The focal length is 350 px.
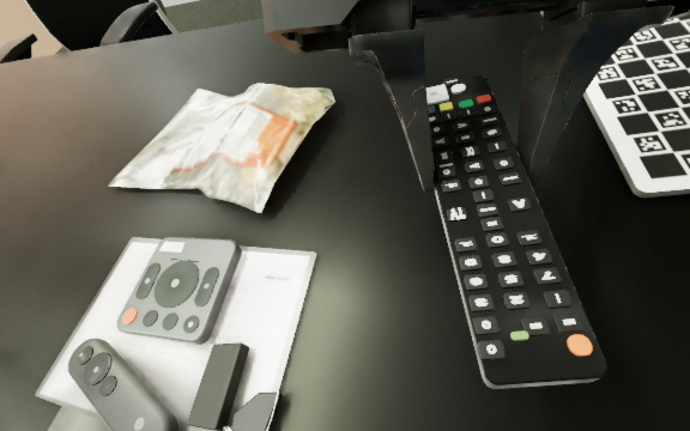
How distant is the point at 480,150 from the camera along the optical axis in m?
0.174

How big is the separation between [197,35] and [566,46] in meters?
0.579

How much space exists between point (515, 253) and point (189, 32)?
62.7 centimetres

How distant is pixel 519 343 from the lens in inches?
4.95

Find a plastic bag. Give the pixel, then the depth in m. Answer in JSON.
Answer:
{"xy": [219, 137], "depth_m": 0.320}

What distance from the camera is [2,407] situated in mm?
271

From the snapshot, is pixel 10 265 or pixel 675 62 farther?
pixel 10 265

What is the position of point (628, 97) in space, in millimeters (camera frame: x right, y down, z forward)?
(219, -91, 270)

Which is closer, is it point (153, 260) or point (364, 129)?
point (153, 260)

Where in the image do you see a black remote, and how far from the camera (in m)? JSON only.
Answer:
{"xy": [538, 337], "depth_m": 0.125}

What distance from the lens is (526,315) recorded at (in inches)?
5.11

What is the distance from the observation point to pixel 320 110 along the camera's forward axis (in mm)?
338

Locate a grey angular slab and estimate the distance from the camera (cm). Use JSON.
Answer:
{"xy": [266, 406], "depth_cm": 21.3}

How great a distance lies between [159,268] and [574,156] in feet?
1.113

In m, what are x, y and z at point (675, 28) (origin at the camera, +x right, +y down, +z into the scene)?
(0.280, -0.159, 0.296)

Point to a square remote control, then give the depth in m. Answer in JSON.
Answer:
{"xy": [183, 281], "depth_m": 0.273}

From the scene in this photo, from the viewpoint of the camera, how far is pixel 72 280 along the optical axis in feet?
1.070

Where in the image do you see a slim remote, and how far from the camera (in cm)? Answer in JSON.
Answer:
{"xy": [110, 378], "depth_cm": 24.0}

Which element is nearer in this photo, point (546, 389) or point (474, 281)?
point (474, 281)

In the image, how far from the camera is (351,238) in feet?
0.895

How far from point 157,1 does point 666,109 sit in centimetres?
141.3

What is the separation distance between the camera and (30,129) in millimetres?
525
